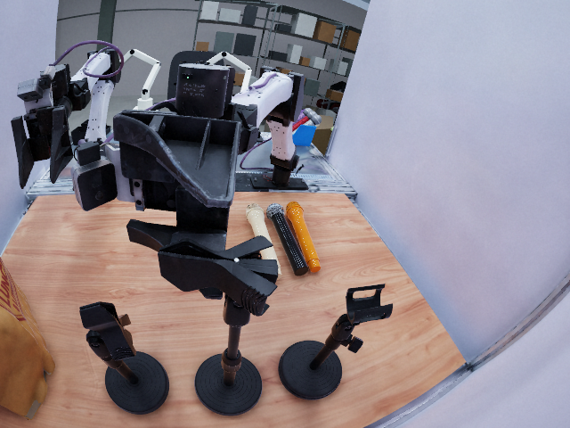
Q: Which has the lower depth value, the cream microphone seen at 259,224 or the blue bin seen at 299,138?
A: cream microphone
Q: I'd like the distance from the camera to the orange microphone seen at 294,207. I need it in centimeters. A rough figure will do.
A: 71
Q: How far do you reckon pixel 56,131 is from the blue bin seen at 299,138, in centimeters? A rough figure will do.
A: 106
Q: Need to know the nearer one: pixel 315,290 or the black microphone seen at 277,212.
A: pixel 315,290
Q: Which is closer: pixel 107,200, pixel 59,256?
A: pixel 107,200
